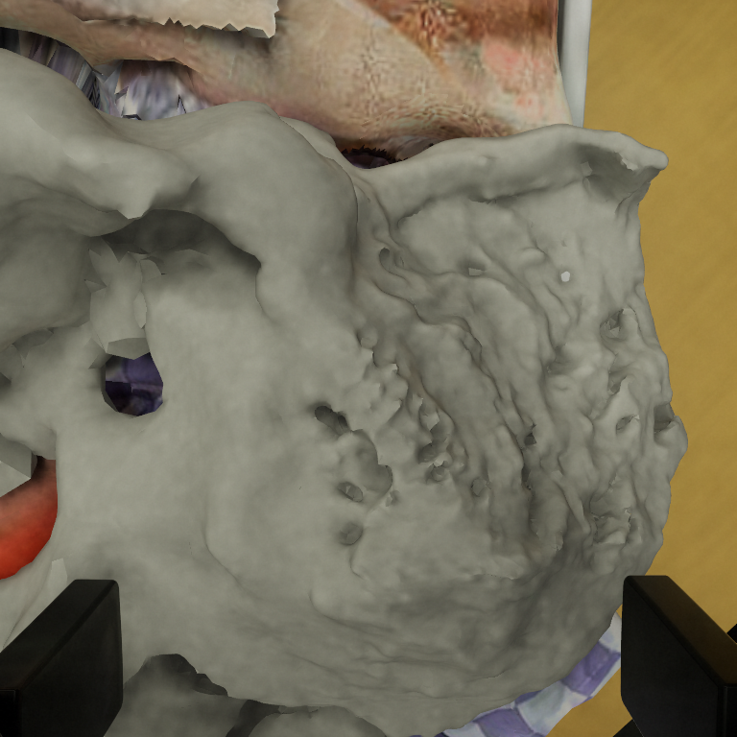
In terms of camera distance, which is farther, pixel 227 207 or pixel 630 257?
pixel 630 257

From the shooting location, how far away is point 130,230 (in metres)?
0.16

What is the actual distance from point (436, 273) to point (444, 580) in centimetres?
6.9

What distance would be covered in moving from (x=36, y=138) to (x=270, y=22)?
6.2cm

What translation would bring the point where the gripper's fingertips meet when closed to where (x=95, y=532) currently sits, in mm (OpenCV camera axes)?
(-53, -12, 12)

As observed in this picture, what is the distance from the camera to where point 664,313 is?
35.9 centimetres

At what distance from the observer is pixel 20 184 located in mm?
124

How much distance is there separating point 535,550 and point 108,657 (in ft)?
0.24

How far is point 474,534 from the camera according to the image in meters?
0.14

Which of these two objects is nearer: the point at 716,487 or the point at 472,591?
the point at 472,591

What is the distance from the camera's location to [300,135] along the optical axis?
0.447ft

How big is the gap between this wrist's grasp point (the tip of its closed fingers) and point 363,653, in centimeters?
1.5

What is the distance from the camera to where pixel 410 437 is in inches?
5.38

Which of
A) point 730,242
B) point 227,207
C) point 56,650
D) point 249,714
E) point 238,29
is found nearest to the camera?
point 56,650

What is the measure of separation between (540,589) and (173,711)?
3.14 inches

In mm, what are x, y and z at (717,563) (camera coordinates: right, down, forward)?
(163, 91, 372)

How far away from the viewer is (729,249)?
35.6cm

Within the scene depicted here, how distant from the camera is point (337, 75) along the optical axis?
17.6 cm

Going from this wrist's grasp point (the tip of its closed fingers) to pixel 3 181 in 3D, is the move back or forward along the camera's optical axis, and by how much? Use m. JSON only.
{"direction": "back", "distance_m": 0.019}

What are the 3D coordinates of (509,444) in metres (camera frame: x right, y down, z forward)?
(0.027, 0.014, 0.151)

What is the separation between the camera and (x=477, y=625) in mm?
148

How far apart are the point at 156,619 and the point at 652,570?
0.28 metres

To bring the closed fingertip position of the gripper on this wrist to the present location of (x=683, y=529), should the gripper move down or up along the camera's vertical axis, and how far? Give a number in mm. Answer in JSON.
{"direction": "down", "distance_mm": 31}

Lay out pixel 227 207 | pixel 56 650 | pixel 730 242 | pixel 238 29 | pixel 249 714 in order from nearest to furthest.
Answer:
1. pixel 56 650
2. pixel 227 207
3. pixel 238 29
4. pixel 249 714
5. pixel 730 242

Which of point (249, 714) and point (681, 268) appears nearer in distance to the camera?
point (249, 714)

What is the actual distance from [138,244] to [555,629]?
117 millimetres

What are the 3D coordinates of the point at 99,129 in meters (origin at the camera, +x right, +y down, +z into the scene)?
(-0.041, -0.036, 0.121)
